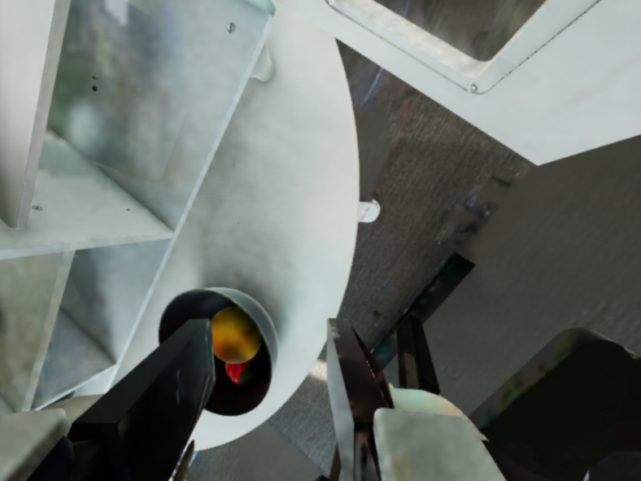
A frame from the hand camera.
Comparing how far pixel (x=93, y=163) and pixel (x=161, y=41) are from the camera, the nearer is pixel (x=161, y=41).
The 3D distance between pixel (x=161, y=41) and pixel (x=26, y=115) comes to 188 millimetres.
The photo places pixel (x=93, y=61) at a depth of 296 millimetres.
